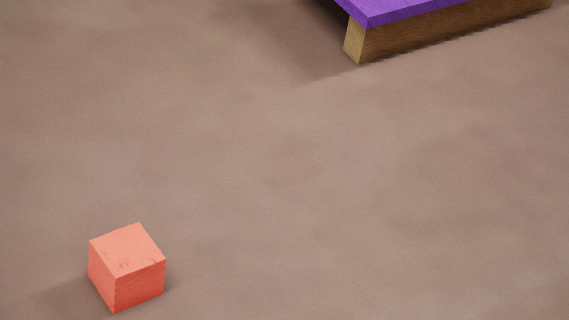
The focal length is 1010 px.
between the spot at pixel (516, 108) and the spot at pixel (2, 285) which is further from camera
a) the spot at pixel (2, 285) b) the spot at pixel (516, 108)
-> b)
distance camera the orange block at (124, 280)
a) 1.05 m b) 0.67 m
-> a)
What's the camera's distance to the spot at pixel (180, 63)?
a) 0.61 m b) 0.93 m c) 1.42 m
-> c)
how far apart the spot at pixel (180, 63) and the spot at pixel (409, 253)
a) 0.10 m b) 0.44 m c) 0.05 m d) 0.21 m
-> b)
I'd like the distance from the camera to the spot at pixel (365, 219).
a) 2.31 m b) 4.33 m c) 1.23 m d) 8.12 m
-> c)
